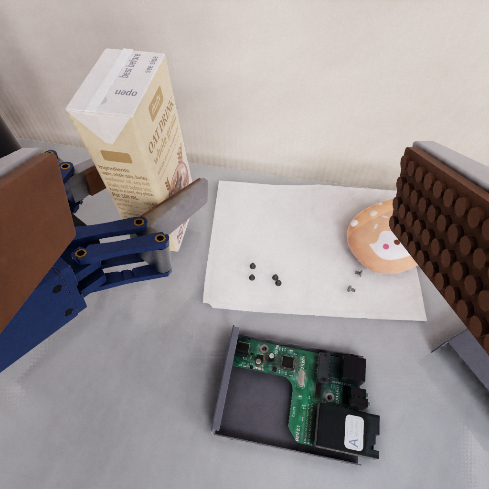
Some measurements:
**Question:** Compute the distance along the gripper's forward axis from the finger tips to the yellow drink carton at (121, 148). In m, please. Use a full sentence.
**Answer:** The approach-axis offset between the TCP and the yellow drink carton at (121, 148) is 0.118 m.

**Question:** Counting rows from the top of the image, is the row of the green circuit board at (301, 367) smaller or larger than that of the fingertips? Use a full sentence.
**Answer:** The row number is larger for the green circuit board at (301, 367).

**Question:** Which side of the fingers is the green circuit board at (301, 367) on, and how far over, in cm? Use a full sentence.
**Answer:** The left/right gap between the gripper fingers and the green circuit board at (301, 367) measures 4.6 cm to the right.

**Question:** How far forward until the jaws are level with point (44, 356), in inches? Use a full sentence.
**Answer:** Along the tool axis, point (44, 356) sits beyond the tool tip by 4.5 in.

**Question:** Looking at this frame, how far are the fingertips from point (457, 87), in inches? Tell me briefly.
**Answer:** Right now, point (457, 87) is 10.7 in from the gripper tips.

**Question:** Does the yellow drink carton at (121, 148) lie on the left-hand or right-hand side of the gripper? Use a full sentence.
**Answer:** The lateral correction needed for the yellow drink carton at (121, 148) is to the left.

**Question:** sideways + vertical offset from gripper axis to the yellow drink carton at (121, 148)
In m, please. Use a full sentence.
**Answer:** Move the gripper 0.062 m to the left and 0.024 m down.

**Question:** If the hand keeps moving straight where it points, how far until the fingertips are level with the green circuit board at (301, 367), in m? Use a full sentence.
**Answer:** To be level with the green circuit board at (301, 367), the gripper must still advance 0.100 m.

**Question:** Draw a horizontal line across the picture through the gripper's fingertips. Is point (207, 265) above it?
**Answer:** No.

